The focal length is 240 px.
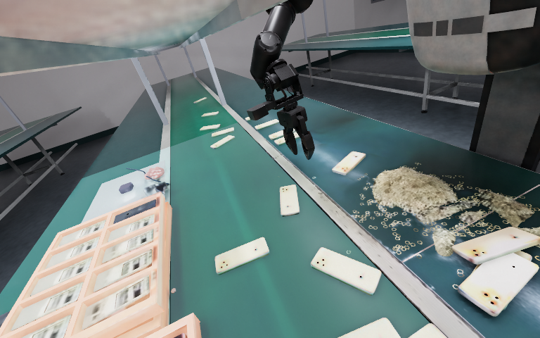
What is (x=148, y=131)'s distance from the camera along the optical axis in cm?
165.8

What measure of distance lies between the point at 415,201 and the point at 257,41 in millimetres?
563

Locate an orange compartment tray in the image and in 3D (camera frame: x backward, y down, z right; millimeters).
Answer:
(75, 324), at (-415, 274, -341)

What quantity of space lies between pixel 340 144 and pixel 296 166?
0.640 feet

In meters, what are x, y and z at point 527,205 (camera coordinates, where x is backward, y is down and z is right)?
(-0.471, 0.072, 0.513)

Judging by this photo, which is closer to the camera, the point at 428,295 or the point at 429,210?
the point at 428,295

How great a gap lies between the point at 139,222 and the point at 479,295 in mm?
726

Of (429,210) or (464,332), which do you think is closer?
(464,332)

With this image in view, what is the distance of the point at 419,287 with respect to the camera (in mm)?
391

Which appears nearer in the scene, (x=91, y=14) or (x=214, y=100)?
(x=91, y=14)

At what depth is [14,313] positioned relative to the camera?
1.541 ft

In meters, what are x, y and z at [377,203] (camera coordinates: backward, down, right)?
(-0.570, 0.084, 0.259)

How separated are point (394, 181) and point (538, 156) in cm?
33.2

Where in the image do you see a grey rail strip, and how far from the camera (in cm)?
(429,310), 36.1 cm

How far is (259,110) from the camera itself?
2.106ft

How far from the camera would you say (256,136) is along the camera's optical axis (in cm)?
109.9

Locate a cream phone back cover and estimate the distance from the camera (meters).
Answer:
[344,169], 0.706 meters

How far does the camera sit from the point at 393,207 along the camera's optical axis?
21.60 inches

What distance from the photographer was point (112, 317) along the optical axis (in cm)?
40.8

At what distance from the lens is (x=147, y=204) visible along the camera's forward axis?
0.71m
